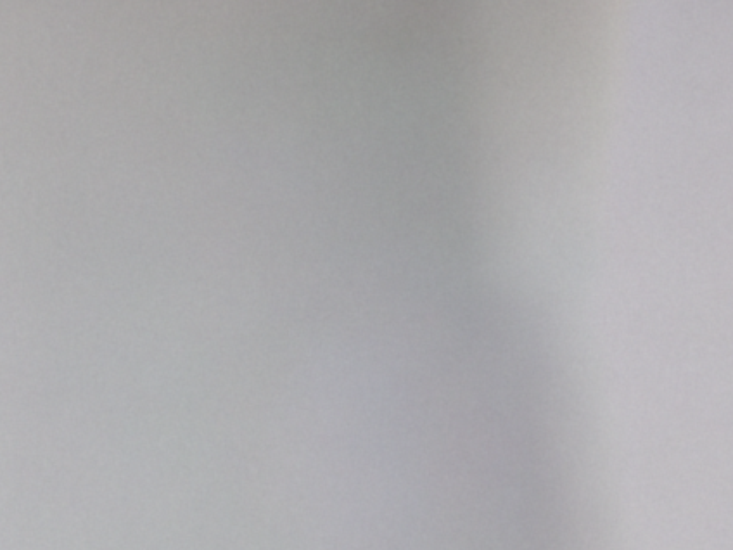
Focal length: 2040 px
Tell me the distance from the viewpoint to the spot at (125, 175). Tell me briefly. The z-distance from the camera to the spot at (125, 175) is 35.8 centimeters.
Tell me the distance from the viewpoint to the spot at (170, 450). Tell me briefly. The z-distance from the camera to the spot at (170, 450) is 35.3 centimeters.
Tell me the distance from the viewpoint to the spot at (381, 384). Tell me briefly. The z-distance from the camera to the spot at (381, 384) is 36.0 centimeters.
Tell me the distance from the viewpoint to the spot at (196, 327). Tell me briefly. The z-distance from the camera to the spot at (196, 327) is 35.7 centimeters.
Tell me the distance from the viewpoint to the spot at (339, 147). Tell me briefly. The z-distance from the camera to the spot at (339, 147) is 36.4 centimeters.
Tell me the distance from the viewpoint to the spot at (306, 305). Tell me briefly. The z-distance from the camera to the spot at (306, 305) is 36.0 centimeters.
